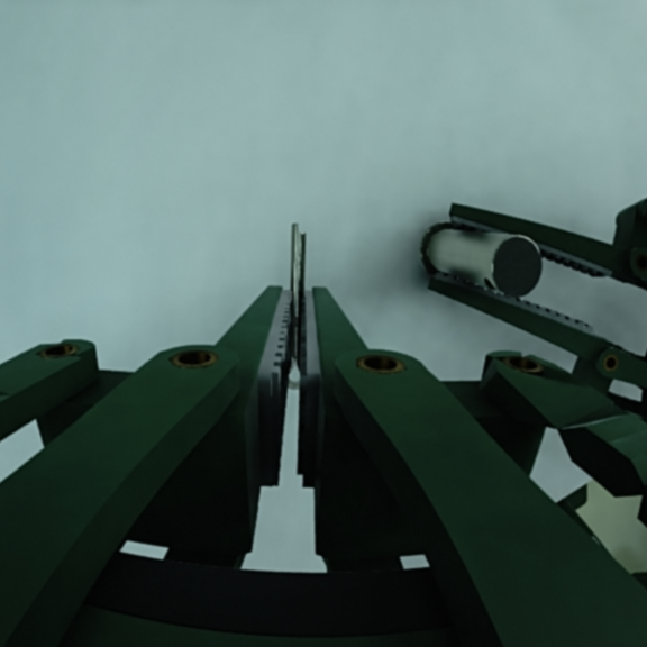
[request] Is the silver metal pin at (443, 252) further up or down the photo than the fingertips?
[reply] up
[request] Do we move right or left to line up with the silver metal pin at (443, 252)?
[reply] right
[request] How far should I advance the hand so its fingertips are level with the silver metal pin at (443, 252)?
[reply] approx. 3.2 centimeters
